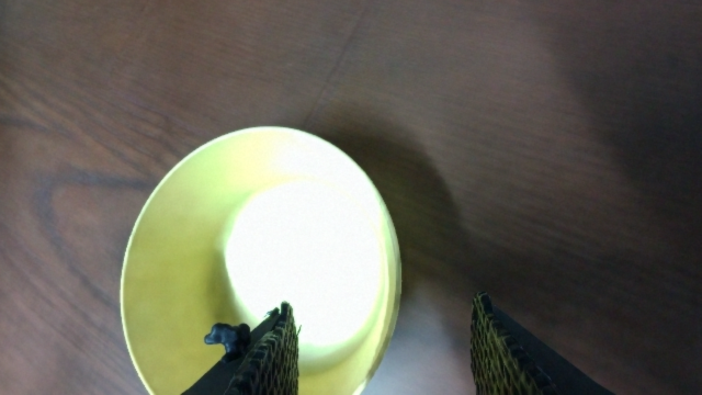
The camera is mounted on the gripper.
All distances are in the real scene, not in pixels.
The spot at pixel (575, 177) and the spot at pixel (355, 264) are 4.2 inches apart.
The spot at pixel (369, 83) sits 7.4 inches from the camera.
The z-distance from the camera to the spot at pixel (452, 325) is 6.0 inches.
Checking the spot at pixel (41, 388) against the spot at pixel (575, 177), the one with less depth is the spot at pixel (575, 177).
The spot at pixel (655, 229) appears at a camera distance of 5.5 inches.
